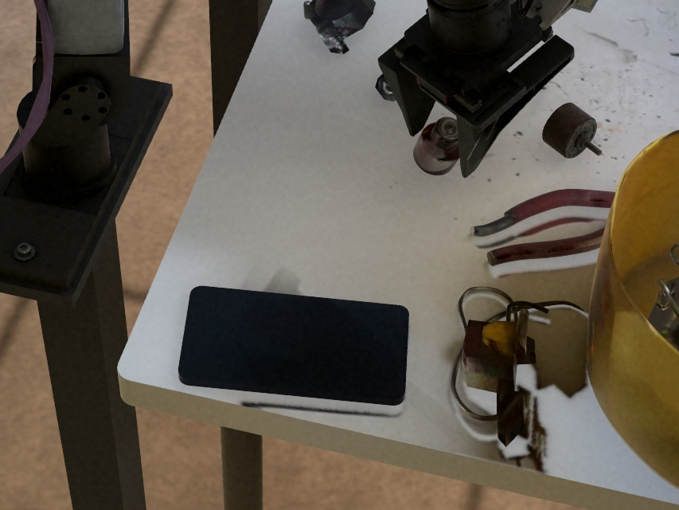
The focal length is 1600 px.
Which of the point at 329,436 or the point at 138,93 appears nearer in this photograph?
the point at 329,436

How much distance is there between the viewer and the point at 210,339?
110.5cm

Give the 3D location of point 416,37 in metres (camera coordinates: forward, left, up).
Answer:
(1.146, -0.055, 0.156)

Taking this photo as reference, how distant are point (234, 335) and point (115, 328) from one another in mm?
257

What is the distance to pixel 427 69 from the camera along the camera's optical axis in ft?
3.73

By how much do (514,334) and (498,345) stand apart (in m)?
0.01

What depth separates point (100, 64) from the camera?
1.07 m

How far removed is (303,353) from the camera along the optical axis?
110.0 cm

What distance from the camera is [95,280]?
124.9 cm

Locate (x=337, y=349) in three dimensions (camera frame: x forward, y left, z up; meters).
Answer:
(1.103, 0.002, -0.065)

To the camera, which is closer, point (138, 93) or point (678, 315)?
point (678, 315)

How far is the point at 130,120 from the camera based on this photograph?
1221 millimetres

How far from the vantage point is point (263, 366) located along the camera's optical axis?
3.581 ft

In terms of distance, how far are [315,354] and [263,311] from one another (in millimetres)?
52

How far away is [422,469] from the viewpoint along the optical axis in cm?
108.3

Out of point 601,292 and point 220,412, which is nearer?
point 601,292

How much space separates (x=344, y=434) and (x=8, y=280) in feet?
0.86
